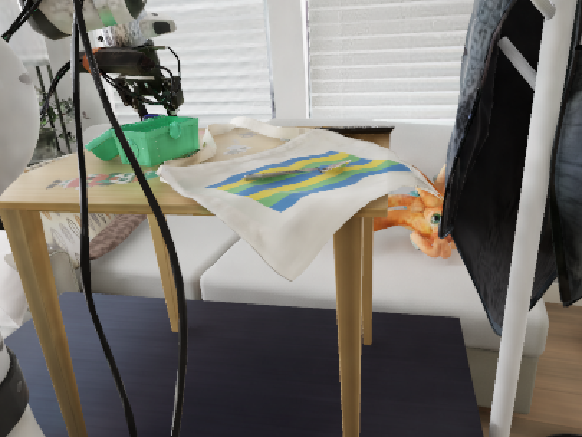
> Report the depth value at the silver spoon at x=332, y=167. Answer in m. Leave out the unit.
0.651
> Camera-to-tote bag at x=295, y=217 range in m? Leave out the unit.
0.523
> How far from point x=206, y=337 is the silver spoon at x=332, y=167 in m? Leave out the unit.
0.720
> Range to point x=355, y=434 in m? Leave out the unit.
0.717
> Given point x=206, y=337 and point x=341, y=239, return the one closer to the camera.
point x=341, y=239
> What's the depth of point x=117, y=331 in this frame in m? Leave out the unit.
1.248
